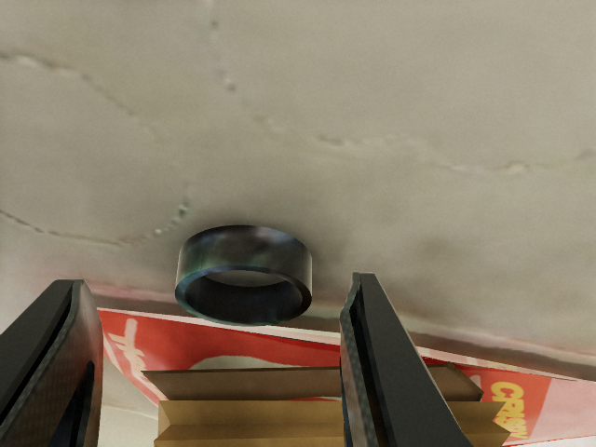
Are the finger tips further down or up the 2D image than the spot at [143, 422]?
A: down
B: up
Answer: B
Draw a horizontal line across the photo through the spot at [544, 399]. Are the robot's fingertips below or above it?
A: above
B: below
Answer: A
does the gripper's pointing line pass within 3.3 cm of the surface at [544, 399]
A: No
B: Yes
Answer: A
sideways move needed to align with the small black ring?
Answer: right 0.1 cm
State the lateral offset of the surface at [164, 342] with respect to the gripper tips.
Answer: left 1.3 cm
